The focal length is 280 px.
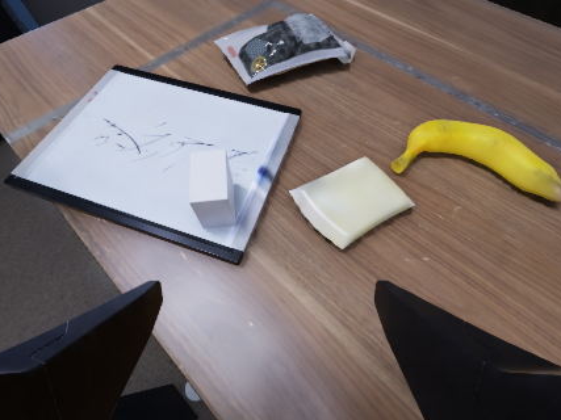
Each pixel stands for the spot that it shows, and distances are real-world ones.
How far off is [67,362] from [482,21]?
668 millimetres

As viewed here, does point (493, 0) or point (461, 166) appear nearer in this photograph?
point (461, 166)

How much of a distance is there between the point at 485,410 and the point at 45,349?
0.330 ft

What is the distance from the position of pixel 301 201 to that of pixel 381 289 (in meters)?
0.18

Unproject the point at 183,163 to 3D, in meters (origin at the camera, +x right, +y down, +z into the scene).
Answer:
(-0.110, -0.053, 0.311)

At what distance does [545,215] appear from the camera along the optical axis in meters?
0.30

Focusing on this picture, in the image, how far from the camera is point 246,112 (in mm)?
350

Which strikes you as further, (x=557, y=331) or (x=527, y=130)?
(x=527, y=130)

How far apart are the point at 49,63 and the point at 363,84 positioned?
46.1 cm

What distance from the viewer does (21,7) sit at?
1208mm

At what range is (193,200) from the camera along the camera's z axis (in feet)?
0.74

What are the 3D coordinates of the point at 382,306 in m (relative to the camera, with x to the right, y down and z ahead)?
(0.038, 0.036, 0.105)

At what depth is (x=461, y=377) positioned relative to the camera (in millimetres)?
68

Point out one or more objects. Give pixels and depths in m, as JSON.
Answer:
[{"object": "small whiteboard", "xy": [112, 162], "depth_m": 0.309}, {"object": "pale yellow sponge", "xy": [346, 197], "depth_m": 0.285}, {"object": "yellow banana", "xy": [523, 173], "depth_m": 0.300}, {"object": "package", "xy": [305, 36], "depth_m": 0.370}, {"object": "block", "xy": [216, 205], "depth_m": 0.234}]

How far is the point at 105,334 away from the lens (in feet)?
0.26

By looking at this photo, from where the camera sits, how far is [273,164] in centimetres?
31.1

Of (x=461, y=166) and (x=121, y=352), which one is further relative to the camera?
(x=461, y=166)

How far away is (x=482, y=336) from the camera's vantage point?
72mm
